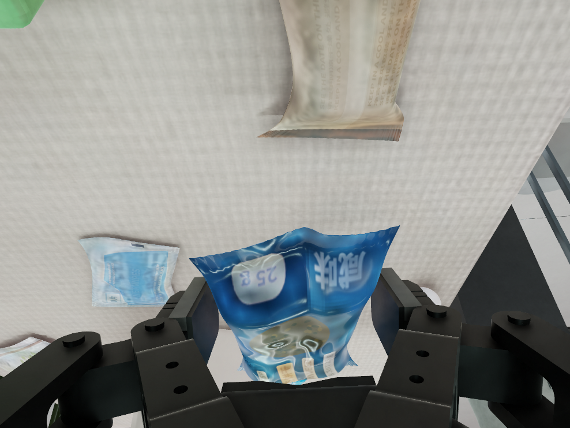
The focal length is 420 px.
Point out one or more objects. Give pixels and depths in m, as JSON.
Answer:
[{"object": "blue snack packet", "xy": [316, 288], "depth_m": 0.127}, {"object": "brown snack packet", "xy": [366, 37], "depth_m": 0.182}]

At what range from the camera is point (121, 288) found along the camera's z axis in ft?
1.31

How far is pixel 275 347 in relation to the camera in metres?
0.15

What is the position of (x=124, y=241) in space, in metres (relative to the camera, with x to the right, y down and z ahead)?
(-0.131, 0.023, 0.348)

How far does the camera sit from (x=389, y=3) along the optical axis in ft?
0.56

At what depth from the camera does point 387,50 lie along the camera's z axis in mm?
188

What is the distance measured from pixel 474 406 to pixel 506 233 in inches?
10.85

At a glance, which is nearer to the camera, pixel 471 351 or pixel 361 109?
pixel 471 351

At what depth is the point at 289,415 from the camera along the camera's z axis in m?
0.07

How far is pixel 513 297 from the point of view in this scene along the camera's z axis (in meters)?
0.63

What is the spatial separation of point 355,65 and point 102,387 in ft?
0.53

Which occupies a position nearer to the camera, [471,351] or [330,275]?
[471,351]

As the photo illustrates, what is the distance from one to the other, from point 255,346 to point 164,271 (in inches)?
9.91

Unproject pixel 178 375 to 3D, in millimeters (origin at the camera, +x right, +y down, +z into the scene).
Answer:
(-20, 30, 79)

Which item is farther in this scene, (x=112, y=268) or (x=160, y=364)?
(x=112, y=268)

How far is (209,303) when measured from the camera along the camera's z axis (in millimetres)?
142

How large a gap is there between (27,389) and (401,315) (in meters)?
0.09

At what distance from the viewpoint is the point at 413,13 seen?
7.01 inches
